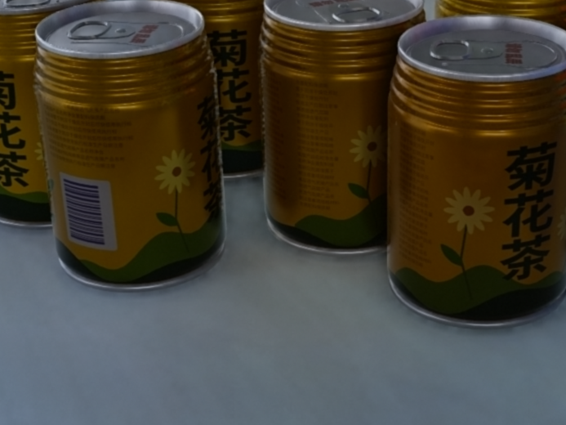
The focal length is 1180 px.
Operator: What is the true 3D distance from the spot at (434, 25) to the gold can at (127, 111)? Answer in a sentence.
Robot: It's about 0.108m.
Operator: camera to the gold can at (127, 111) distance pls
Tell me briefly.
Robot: 0.389m, roughly.
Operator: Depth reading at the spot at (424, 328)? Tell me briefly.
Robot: Maybe 0.396m.
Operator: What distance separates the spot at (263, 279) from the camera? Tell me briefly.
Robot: About 0.428m.
